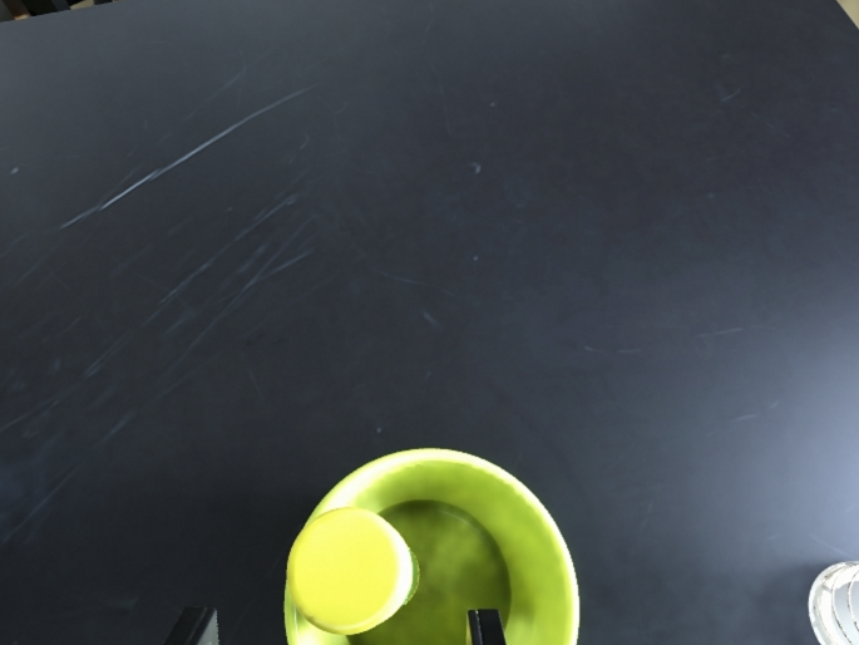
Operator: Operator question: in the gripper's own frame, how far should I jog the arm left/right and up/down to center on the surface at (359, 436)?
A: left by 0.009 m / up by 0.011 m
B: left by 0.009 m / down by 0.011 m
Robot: B
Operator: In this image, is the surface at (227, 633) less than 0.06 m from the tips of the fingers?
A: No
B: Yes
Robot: A
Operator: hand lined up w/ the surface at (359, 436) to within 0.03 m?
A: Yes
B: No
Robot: A
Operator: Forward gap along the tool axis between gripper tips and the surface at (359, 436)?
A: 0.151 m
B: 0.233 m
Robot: A
